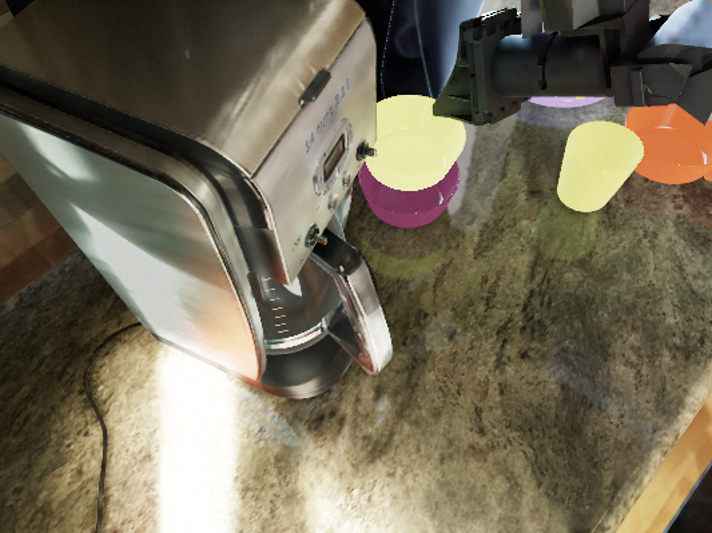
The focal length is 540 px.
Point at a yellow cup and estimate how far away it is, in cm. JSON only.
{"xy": [612, 162], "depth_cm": 63.0}
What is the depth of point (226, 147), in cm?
28.1
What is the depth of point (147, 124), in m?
0.292
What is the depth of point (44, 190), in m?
0.386
